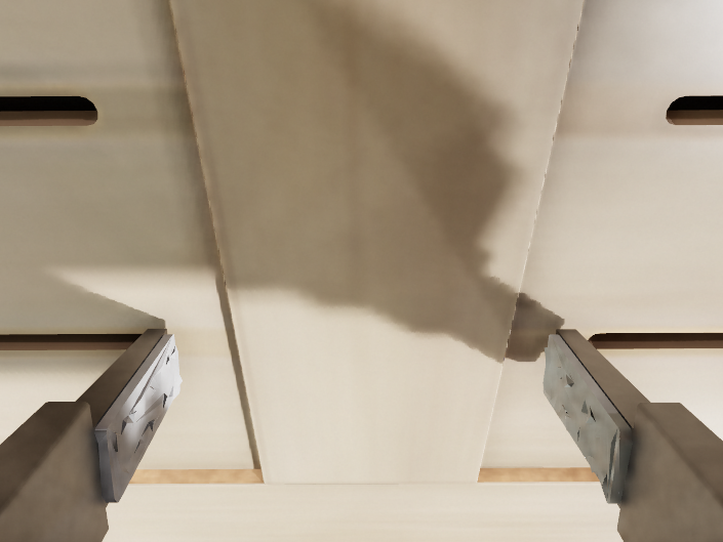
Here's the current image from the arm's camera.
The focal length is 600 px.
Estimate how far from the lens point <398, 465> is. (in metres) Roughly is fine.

About 0.17m from the camera.

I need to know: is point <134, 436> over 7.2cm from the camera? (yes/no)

yes

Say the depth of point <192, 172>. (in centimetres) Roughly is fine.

11cm.

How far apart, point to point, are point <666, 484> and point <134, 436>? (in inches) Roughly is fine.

Somewhere around 4in.

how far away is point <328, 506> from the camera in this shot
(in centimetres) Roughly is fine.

I'd say 18cm.

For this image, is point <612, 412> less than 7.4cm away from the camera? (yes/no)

no

